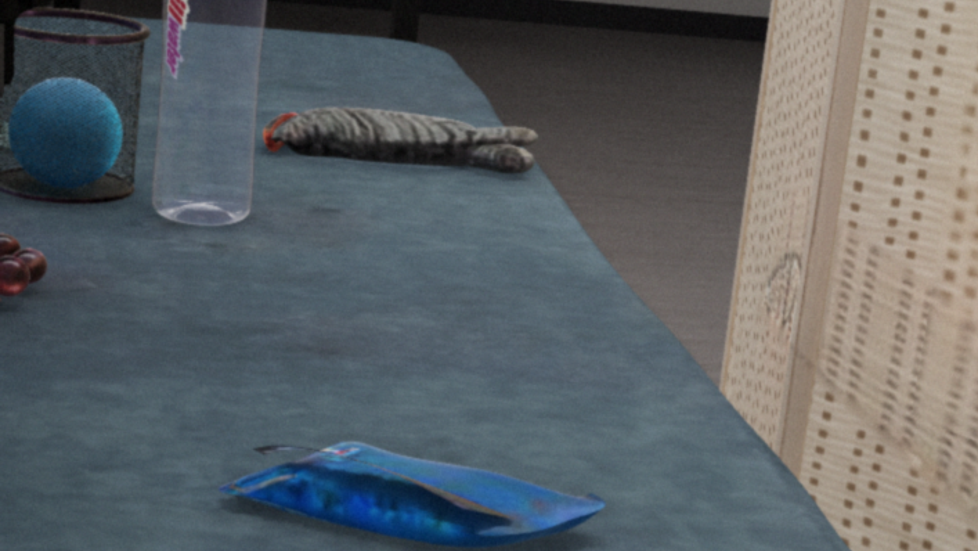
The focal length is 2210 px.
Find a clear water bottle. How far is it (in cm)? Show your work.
Location: (202, 155)
Endpoints: (160, 77), (258, 83)
Size in pixels = √((258 - 160)² + (83 - 77)²) = 98 px
Actual size ≈ 5.3 cm
Distance from the camera = focal length × actual size / size in pixels = 2210 × 5.3 / 98 = 119.5 cm
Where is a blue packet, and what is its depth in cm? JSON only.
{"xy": [334, 496], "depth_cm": 83.3}
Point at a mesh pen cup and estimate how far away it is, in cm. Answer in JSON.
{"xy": [21, 179], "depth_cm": 127.0}
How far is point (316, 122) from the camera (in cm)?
142.3
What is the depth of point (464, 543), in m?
0.826
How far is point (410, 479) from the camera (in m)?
0.827
